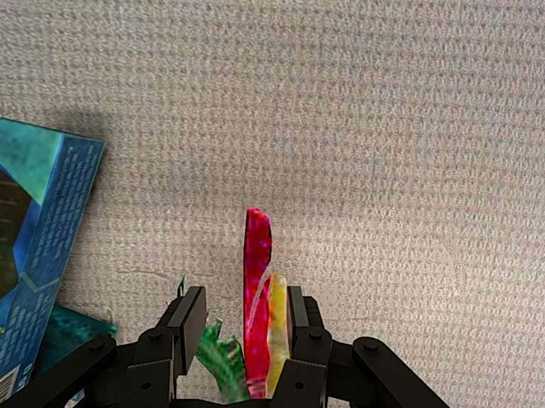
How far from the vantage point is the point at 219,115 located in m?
0.236

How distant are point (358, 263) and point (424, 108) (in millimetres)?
131

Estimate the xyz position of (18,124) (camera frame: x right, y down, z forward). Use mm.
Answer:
(-151, -47, 188)

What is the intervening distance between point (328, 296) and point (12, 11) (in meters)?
0.317

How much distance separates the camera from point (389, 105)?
0.235m

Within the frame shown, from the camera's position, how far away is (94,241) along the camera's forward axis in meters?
0.258

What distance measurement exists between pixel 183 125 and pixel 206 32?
0.067 meters

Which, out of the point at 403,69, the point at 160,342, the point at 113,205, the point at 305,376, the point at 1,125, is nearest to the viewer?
the point at 305,376

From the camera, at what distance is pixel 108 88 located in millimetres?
232

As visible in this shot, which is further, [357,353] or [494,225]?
[494,225]

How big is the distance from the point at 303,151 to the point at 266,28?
0.296ft

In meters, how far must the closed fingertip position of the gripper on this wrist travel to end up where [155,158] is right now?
0.146

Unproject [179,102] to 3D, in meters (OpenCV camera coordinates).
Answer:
(-0.069, -0.076, 0.234)

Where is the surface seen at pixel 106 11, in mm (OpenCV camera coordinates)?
(-116, -135, 221)

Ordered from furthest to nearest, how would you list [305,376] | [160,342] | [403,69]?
[403,69] → [160,342] → [305,376]

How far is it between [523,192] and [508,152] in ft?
0.115

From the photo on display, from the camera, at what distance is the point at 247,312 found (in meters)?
0.188

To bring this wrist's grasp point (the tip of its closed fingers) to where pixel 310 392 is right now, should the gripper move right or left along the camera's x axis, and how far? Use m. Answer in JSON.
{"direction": "right", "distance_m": 0.023}

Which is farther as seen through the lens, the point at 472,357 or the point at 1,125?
the point at 472,357

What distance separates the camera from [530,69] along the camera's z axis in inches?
9.01

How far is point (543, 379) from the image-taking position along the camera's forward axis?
0.286m

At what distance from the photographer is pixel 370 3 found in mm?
220

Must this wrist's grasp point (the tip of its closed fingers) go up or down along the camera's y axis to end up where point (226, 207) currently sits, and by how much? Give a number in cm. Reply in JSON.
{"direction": "up", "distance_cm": 4.9}

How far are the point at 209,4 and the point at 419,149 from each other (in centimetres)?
18.6

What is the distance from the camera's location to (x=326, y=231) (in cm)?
25.6

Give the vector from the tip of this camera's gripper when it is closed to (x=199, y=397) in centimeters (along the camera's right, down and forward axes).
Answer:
(-5.4, 12.7, 13.5)

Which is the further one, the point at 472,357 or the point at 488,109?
the point at 472,357
